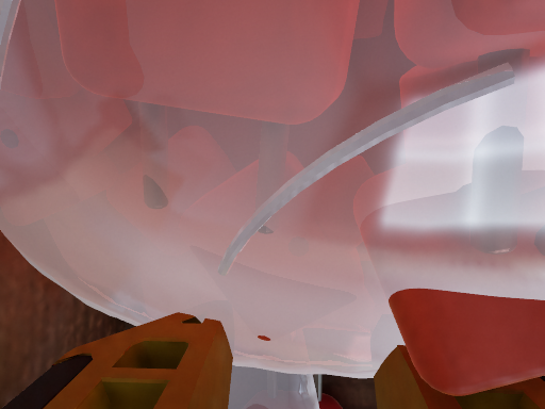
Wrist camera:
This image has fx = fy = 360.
### What's the straight distance from the spot at (224, 397) over to the spot at (217, 399)?
a. 2 centimeters
b. 1 centimeter
b.

### Compute the depth difference, the spot at (37, 289) minus the spot at (393, 307).
a. 9 centimeters
b. 3 centimeters
c. 5 centimeters
d. 2 centimeters
c.

### am i right that the spot at (420, 367) is further from camera than the spot at (224, 397)
a. Yes
b. No
b.

### I want to know how far the spot at (37, 289) is from the spot at (208, 318).
a. 5 centimeters
b. 3 centimeters
a.

### Estimate the distance between the camera and the spot at (217, 399).
a. 5 centimeters
b. 7 centimeters
c. 3 centimeters
b.

### Tell me which of the spot at (326, 385) and the spot at (208, 318) sits nearer to the lens.
a. the spot at (326, 385)
b. the spot at (208, 318)
b.

### Using depth, how far is the spot at (393, 307) from the spot at (420, 367) (cm)? A rough figure will do.
1 centimeter

